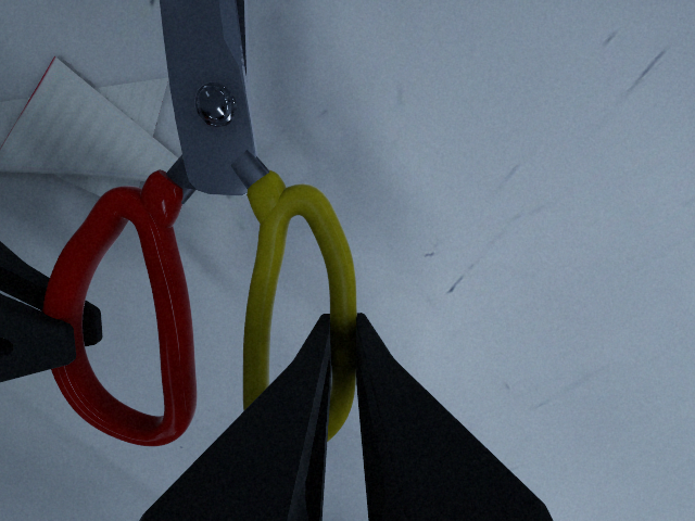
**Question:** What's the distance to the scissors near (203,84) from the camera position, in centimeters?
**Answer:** 8.3 cm

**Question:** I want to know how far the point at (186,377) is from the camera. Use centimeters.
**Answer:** 11.0 cm

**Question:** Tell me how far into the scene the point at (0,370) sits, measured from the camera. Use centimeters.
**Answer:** 9.9 cm

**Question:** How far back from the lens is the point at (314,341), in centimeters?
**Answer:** 8.7 cm

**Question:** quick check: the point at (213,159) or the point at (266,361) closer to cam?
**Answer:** The point at (213,159)

